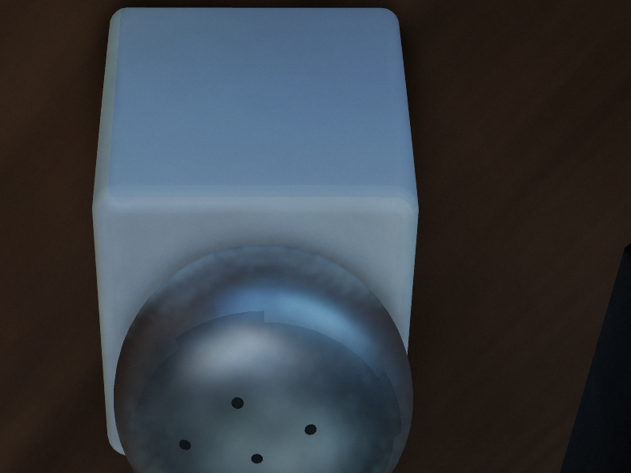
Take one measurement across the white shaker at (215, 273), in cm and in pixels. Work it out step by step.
True size ≈ 2.9 cm
Edges: (96, 273), (413, 274)
Apparent size = √((413 - 96)² + (274 - 273)²) = 317 px
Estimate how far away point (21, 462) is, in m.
0.184
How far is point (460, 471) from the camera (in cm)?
18.3
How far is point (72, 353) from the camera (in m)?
0.174
